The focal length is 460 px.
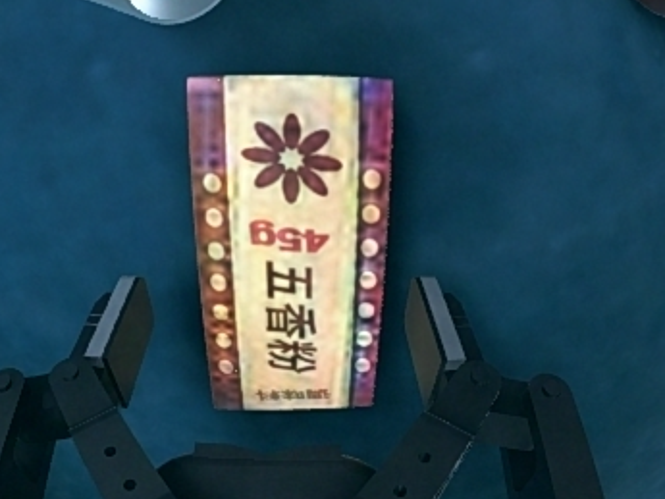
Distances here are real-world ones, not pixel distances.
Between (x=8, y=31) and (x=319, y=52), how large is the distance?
119 mm

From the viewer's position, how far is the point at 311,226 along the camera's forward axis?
13.4cm

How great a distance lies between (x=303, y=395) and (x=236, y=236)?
0.062 m

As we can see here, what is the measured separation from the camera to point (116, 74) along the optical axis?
136 millimetres

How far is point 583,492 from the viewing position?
77mm

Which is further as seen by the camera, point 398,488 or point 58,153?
point 58,153

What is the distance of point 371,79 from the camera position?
121 mm

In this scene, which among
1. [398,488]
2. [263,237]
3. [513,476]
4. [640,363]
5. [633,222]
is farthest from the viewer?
[640,363]

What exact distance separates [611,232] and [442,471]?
13.8 centimetres

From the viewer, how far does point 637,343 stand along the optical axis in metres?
0.186

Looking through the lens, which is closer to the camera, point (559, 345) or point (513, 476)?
point (513, 476)

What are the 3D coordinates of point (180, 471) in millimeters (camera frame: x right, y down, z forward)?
(-30, 45, 81)

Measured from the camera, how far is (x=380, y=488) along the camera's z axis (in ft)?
0.247

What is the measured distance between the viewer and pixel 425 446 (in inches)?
3.28

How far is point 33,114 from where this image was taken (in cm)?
13.8

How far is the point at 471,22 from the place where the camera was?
13.7 cm

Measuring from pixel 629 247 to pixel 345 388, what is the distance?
133 millimetres

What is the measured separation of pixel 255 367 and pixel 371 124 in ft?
0.287

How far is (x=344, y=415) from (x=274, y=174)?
0.111 meters

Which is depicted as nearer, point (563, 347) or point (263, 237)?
point (263, 237)

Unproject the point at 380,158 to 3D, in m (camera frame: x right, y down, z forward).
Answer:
(0.014, -0.026, 0.129)

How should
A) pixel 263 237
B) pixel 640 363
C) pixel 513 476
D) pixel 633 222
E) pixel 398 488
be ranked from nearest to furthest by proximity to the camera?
pixel 398 488, pixel 513 476, pixel 263 237, pixel 633 222, pixel 640 363

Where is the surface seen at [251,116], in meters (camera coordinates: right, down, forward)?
(-0.022, -0.037, 0.123)
